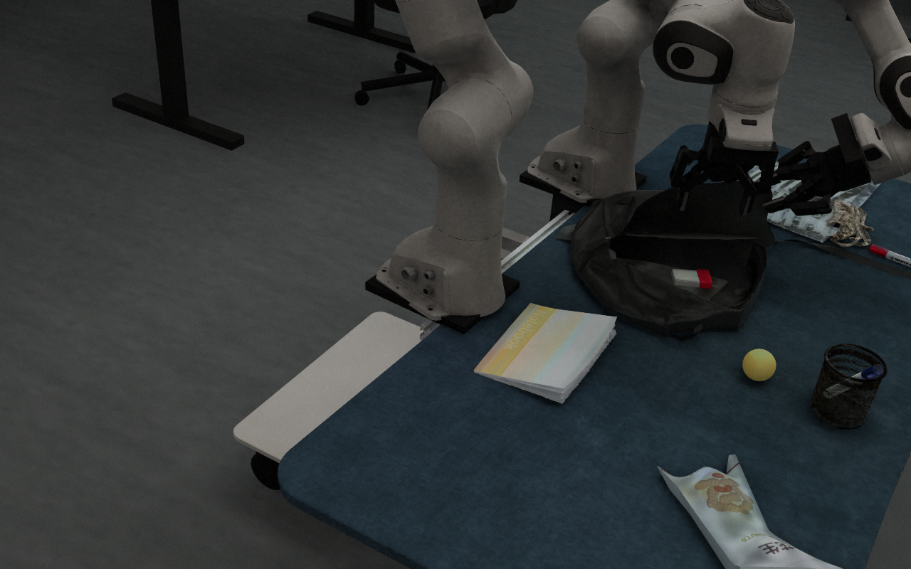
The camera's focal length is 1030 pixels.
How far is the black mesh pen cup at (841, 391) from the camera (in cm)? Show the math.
Real span ≈ 12.8 cm
Edges: (827, 424), (863, 346)
Span in pixels = √((863 − 827)² + (424 − 346)²) = 86 px
Depth = focal length × real span / span in pixels = 1030 × 12.8 / 86 = 153.3 cm
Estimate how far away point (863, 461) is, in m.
1.462
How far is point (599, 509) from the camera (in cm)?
135.5
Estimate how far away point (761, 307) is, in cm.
176.8
